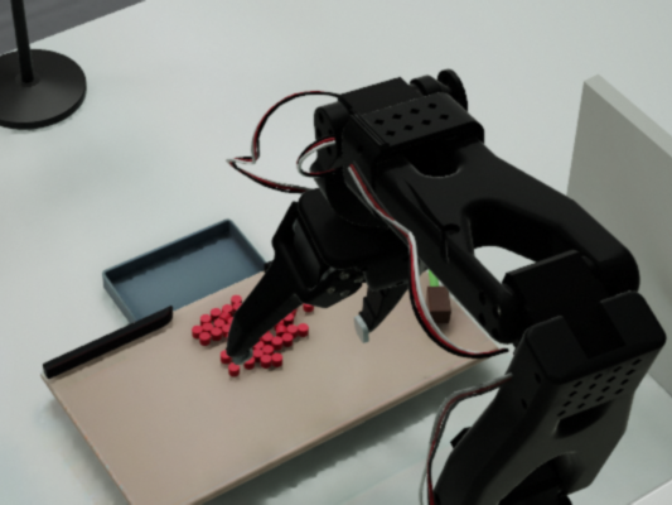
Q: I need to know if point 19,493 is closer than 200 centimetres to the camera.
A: yes
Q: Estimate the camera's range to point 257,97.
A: roughly 105.8 centimetres
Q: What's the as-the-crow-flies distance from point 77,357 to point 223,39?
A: roughly 30.3 centimetres
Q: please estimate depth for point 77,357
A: roughly 87.3 centimetres
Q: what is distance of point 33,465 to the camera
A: roughly 85.5 centimetres
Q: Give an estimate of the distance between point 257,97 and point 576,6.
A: roughly 23.5 centimetres
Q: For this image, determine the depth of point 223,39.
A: roughly 109.7 centimetres
